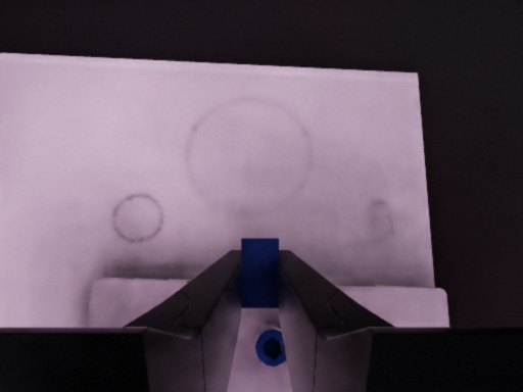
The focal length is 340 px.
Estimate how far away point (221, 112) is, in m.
0.176
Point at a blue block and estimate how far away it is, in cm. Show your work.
Position in the image: (259, 256)
Endpoints: (259, 238), (259, 308)
Size in the image = 308 - 238 = 70 px
Real size ≈ 2.1 cm
Depth = focal length · real size / size in the image = 340 · 2.1 / 70 = 10.2 cm
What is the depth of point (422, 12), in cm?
20.2
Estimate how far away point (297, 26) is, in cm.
19.7
